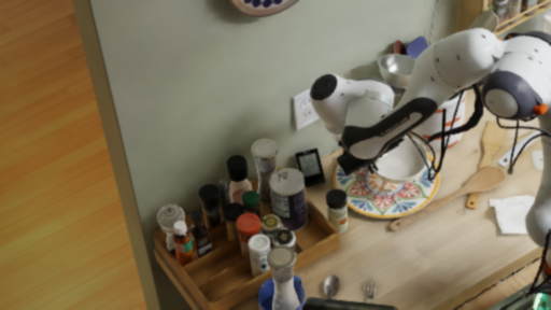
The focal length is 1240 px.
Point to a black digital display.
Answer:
[313, 161]

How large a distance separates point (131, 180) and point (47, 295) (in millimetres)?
1375

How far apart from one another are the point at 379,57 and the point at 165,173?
0.610 metres

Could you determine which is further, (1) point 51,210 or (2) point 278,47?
(1) point 51,210

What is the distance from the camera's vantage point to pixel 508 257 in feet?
9.534

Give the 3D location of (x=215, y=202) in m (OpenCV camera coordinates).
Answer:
(-0.140, 0.113, 2.919)

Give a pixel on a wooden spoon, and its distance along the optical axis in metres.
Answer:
(484, 174), 3.066 metres

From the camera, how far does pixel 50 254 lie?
4179 millimetres

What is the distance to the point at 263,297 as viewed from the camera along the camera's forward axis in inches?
112.46

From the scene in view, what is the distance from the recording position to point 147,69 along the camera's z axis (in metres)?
2.627

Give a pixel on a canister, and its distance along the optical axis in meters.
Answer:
(286, 180), 2.918 meters

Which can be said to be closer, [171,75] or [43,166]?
[171,75]

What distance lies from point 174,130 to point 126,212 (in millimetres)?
319

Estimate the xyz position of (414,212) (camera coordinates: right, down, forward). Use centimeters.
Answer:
(33.7, 13.9, 300.1)

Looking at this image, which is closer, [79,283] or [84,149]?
[79,283]

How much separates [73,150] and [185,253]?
5.622 ft

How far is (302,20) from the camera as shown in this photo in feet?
9.213

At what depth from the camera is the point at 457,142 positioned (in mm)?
3156

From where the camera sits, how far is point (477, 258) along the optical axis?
9.547 feet

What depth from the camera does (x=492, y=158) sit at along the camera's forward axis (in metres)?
3.118
